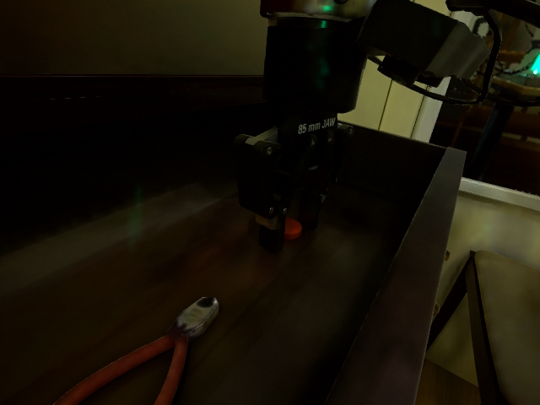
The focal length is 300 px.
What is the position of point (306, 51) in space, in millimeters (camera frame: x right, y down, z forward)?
(23, -97, 195)

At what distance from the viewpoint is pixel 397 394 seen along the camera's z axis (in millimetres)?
86

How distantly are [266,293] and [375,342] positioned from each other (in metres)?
0.14

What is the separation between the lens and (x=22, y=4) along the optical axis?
0.19 m

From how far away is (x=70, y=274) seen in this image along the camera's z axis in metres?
0.22

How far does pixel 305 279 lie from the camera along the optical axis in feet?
0.81

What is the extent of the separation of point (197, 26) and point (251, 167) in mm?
192

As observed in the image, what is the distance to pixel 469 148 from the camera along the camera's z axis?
72.5 cm

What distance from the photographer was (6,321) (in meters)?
0.18

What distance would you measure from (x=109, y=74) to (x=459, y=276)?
87.7 cm

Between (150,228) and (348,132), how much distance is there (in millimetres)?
206

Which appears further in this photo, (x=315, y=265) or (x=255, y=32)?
(x=255, y=32)

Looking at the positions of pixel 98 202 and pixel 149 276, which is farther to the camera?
pixel 98 202

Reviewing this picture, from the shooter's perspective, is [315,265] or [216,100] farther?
[216,100]

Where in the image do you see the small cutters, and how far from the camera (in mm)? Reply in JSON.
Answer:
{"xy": [180, 337], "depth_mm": 175}

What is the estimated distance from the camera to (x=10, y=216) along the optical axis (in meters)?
0.27

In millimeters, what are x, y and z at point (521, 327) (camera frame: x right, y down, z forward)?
(444, 222, 539)

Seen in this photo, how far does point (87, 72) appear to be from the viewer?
0.20m
